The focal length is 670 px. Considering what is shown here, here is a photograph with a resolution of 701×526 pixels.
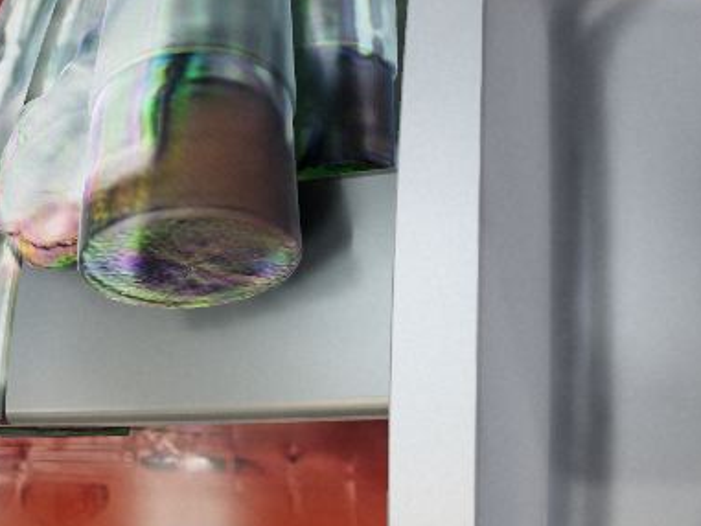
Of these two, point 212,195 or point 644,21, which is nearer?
point 212,195

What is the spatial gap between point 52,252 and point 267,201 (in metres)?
0.11

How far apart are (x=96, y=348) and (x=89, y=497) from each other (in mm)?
1074

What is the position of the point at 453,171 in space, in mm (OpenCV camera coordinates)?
(14, -13, 92)

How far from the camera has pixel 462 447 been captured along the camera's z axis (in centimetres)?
8.4

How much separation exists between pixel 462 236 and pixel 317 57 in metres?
0.15

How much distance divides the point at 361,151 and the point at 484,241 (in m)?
0.13

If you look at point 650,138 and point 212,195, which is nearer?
point 212,195

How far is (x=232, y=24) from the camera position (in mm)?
184

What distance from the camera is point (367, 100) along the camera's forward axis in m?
0.22

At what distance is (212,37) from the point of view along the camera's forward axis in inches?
7.03

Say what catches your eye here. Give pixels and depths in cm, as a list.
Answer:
- bamboo wok brush [186, 135]: 16.3 cm

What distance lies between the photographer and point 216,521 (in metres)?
1.05

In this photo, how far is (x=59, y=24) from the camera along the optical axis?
274 millimetres

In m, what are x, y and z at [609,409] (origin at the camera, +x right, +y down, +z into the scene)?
(0.069, 0.039, 0.167)

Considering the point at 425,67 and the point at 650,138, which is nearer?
the point at 425,67

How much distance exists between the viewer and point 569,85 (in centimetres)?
18.7

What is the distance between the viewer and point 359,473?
994 mm
